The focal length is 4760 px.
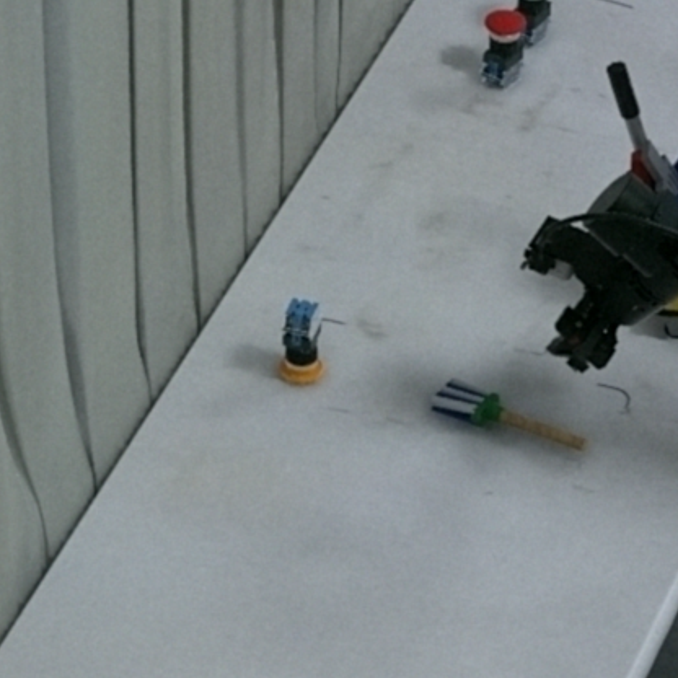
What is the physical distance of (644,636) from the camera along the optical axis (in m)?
4.194

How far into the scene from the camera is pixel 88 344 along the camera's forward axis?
4256 millimetres

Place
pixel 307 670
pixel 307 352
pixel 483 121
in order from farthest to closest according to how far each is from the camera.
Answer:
pixel 483 121 → pixel 307 352 → pixel 307 670

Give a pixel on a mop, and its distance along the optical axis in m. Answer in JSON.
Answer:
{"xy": [463, 400], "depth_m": 4.416}

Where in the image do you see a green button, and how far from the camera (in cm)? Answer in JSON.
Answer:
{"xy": [538, 7], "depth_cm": 487.2}

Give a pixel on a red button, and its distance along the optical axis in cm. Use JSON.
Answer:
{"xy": [501, 52], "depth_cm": 481.2}

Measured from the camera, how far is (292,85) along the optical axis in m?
4.663

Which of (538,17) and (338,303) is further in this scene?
(538,17)

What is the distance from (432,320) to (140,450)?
1.106 feet

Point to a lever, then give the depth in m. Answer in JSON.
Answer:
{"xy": [620, 90], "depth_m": 4.448}

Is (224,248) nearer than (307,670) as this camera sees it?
No

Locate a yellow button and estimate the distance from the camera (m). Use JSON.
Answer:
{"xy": [294, 316], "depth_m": 4.420}

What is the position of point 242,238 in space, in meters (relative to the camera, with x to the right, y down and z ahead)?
(-0.094, -0.097, 4.622)

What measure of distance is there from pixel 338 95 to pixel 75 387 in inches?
26.40

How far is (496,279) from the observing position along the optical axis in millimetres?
4592

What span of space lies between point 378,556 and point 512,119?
0.685 m

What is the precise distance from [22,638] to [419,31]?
100.6 centimetres

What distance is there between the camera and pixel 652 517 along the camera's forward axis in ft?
14.174

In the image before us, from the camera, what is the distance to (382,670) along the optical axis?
163.51 inches

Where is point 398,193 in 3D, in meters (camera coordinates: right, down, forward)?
(0.059, -0.144, 4.698)

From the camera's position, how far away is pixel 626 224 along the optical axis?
4.195m

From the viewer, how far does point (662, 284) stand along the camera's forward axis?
4.224m
